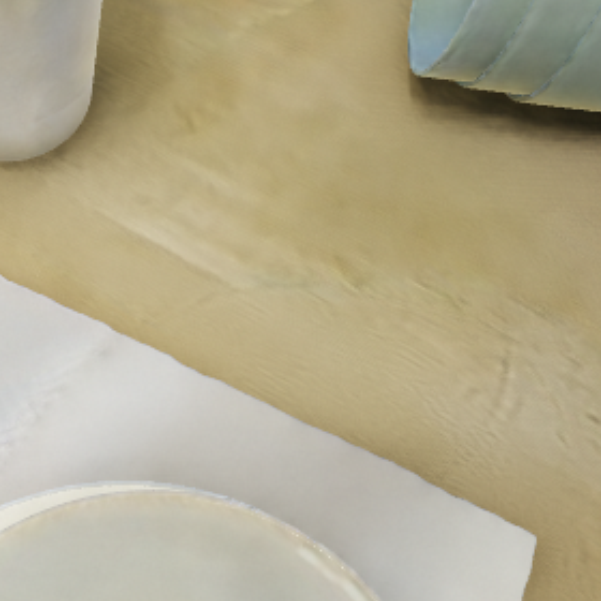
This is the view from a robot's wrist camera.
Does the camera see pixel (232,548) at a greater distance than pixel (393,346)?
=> Nope
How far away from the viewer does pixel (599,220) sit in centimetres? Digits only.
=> 33.5
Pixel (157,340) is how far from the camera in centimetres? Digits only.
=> 29.5
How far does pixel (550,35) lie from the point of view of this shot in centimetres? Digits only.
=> 29.0
